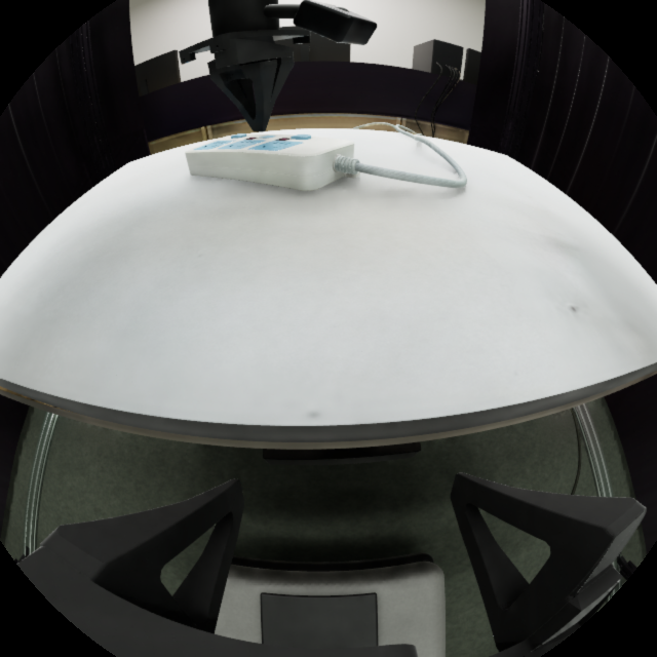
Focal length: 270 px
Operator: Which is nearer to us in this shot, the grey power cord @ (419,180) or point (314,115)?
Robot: the grey power cord @ (419,180)
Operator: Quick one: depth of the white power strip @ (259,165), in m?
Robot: 0.175 m
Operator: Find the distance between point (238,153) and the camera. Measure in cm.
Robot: 17.5 cm
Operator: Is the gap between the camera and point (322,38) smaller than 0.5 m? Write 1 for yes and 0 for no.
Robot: 0
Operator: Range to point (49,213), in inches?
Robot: 28.0 in
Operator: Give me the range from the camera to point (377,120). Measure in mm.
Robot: 1268 mm
